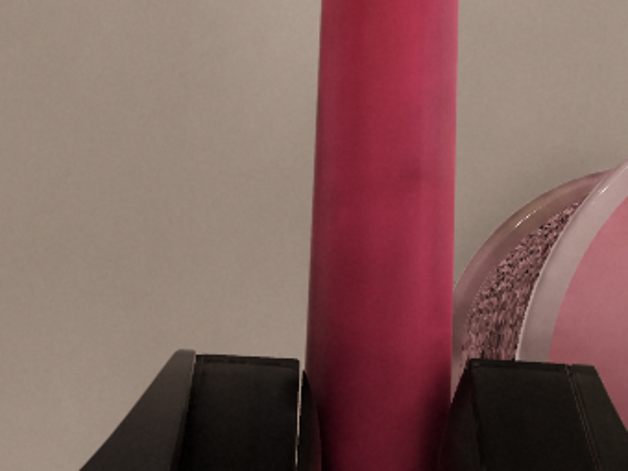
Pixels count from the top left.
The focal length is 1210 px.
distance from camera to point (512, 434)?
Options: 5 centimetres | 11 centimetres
11 centimetres
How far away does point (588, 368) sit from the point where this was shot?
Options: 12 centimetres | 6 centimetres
12 centimetres
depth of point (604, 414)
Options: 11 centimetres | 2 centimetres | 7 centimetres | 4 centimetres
11 centimetres
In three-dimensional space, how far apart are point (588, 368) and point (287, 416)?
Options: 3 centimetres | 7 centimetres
3 centimetres
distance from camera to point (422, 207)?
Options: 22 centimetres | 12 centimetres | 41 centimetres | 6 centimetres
12 centimetres
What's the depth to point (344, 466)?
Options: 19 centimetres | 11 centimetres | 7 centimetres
11 centimetres
